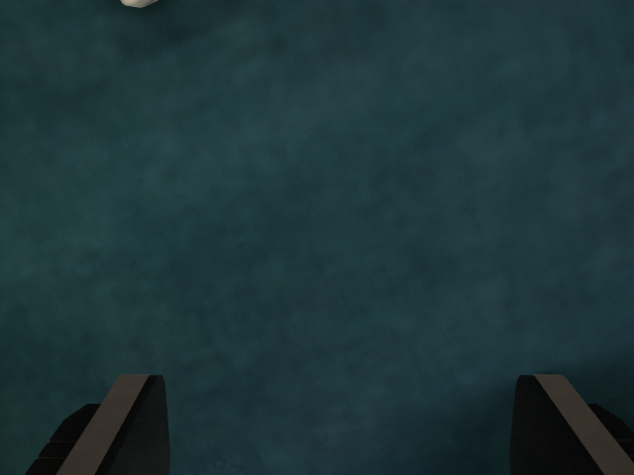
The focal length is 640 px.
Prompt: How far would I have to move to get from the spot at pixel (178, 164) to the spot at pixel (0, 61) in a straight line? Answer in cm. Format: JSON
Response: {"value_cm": 9.2}

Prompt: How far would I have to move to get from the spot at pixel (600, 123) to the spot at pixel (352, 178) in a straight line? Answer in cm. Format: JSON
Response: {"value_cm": 12.0}

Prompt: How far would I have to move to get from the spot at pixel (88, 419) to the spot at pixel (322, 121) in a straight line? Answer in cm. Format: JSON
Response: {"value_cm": 21.8}

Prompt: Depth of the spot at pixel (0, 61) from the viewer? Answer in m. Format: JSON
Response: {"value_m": 0.292}

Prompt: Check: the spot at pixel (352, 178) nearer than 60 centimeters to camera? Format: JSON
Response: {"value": true}

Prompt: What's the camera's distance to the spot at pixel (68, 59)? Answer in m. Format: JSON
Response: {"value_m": 0.291}

